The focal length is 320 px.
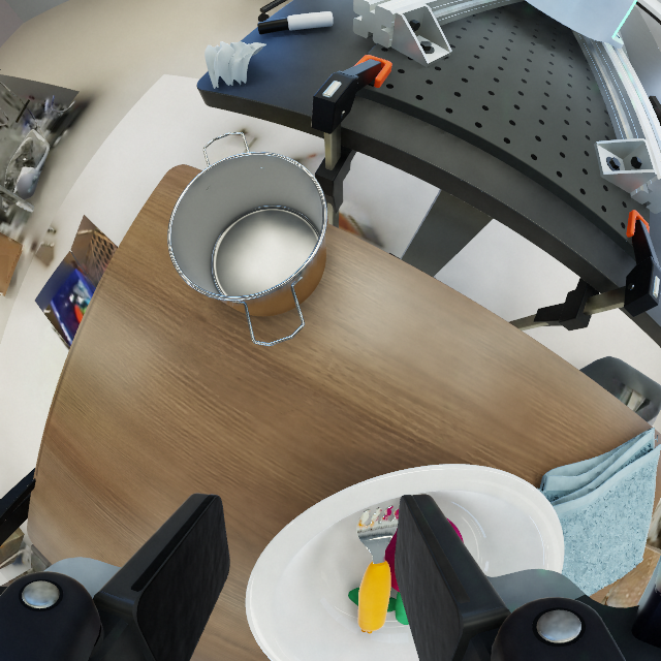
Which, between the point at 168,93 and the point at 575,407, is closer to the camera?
the point at 575,407

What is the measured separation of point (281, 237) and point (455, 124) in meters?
0.161

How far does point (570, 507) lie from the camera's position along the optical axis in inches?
6.88

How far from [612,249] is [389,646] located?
0.375 meters

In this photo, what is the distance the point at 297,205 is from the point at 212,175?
0.226 feet

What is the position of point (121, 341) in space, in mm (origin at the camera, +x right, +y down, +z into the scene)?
(-170, 9, 226)

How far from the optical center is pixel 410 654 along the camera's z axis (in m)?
0.156

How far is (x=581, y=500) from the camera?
0.174 meters

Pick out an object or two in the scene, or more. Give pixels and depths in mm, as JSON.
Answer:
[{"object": "orange-handled fork", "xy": [380, 532], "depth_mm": 165}, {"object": "steel pot", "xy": [262, 262], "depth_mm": 230}, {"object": "crumpled wipe", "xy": [227, 59], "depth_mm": 198}, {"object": "marker", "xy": [271, 25], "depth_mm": 218}]

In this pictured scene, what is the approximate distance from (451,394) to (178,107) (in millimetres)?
1464

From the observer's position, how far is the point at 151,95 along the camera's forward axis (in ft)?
3.442

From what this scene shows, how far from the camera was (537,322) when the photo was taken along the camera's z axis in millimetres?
311

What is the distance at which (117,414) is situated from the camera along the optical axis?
0.718 ft

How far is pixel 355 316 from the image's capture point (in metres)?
0.225

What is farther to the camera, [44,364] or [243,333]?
[44,364]

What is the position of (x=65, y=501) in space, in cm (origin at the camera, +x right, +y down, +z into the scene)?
(-25.7, 16.6, 20.9)

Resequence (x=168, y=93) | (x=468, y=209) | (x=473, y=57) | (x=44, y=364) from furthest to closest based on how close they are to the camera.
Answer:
1. (x=168, y=93)
2. (x=44, y=364)
3. (x=468, y=209)
4. (x=473, y=57)

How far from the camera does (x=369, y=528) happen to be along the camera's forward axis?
0.162m
